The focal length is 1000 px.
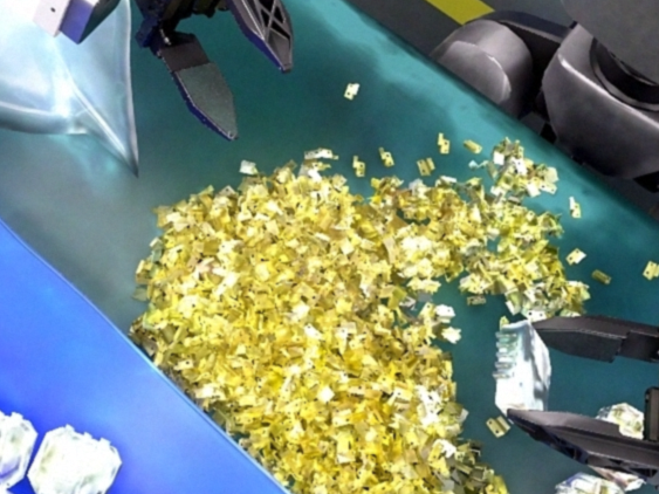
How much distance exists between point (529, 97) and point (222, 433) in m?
0.43

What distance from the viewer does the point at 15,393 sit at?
619mm

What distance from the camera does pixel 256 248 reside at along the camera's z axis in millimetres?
675

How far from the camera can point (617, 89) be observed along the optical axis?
2.538 ft

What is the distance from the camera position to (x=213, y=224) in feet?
2.24

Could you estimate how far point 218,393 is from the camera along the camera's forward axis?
2.119 ft

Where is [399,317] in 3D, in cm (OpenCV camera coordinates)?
(4.7, 4.8, 67.3)

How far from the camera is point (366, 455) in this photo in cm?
63.5

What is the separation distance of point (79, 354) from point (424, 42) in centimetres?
118.2

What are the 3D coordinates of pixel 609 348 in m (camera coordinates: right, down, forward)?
(0.147, 0.053, 0.528)

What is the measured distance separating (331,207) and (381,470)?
18.9 cm

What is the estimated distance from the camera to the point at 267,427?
630 millimetres

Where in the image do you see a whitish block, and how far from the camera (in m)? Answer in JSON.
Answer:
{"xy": [527, 354], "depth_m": 0.513}

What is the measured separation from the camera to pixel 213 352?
0.65m
